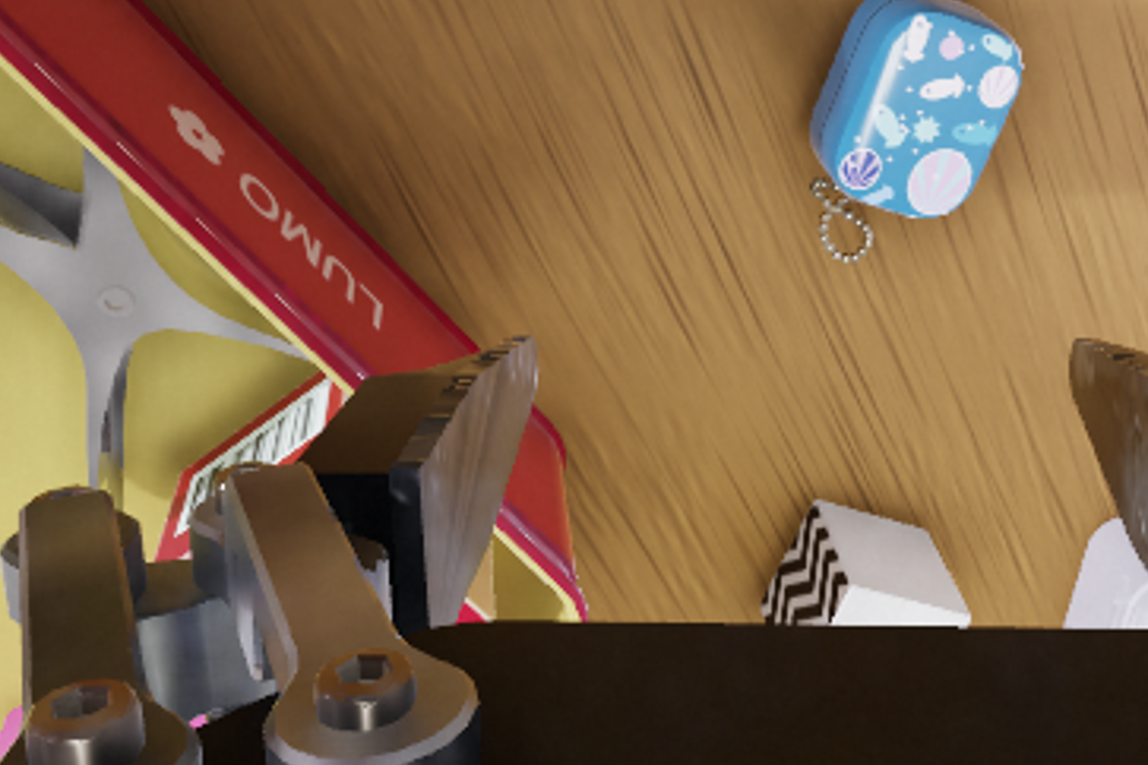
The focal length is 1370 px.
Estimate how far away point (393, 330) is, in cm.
24.5
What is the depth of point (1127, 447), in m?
0.155
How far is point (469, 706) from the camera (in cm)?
7.3
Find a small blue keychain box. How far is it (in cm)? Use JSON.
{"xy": [909, 134], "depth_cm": 25.5}
